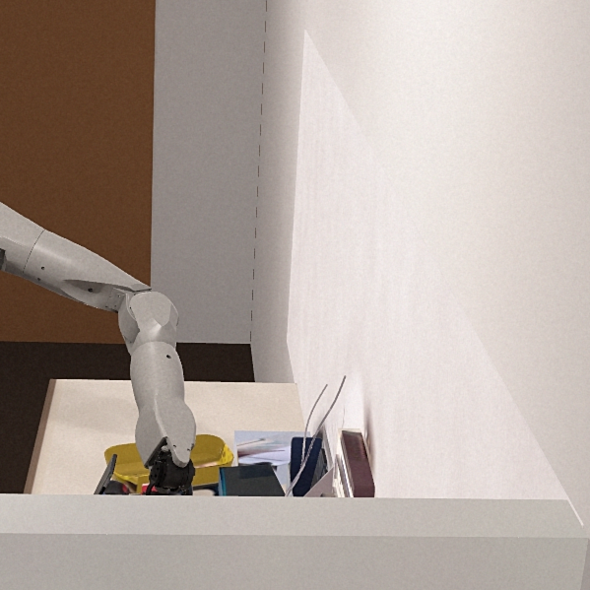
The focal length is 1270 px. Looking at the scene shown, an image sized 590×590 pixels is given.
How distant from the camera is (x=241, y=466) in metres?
2.85

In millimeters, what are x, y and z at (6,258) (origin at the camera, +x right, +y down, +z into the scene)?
(-606, -76, 2656)

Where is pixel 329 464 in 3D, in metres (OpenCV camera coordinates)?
(0.072, 0.352, 2.635)

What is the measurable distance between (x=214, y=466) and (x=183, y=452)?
20.15 inches

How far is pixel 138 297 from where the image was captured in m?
2.66

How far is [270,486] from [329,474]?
236 mm

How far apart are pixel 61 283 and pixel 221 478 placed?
55.6 centimetres

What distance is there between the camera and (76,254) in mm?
2675

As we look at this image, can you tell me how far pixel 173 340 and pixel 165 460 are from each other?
1.149 feet

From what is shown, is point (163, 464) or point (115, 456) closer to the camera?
point (163, 464)

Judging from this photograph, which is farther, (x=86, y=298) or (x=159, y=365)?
(x=86, y=298)

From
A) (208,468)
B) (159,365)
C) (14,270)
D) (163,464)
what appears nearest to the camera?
(163,464)

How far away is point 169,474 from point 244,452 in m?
0.60

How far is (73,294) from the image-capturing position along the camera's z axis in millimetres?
2690

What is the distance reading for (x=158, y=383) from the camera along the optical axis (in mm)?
2483

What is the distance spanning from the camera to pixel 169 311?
2.65 m

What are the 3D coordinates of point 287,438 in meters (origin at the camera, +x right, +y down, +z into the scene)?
(-0.019, 0.341, 3.000)

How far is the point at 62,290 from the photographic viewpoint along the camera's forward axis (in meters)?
2.68

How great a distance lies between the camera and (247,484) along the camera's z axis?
109.36 inches

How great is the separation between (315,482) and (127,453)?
488mm

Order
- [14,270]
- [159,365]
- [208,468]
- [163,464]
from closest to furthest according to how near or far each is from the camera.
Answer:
[163,464] < [159,365] < [14,270] < [208,468]

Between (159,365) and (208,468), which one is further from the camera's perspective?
(208,468)

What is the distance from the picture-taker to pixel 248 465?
288.2 centimetres
